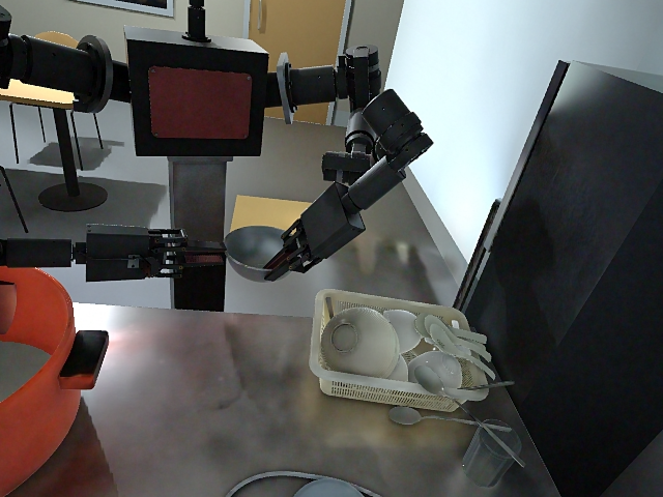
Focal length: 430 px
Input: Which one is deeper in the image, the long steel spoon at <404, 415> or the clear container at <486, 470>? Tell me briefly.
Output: The long steel spoon.
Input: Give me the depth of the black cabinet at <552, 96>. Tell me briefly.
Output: Roughly 96.8 centimetres.
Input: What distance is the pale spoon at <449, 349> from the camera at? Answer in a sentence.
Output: The depth is 97.4 centimetres.
